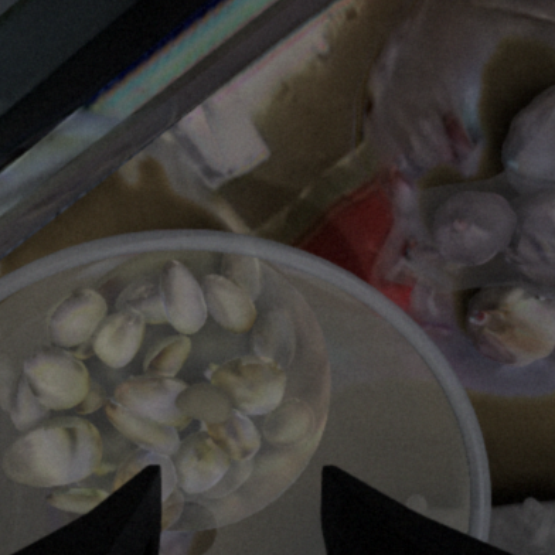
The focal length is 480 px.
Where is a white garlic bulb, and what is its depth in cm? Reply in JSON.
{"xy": [500, 315], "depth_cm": 22.2}
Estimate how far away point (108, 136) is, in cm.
15.0
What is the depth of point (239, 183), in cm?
24.2
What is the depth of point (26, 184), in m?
0.146
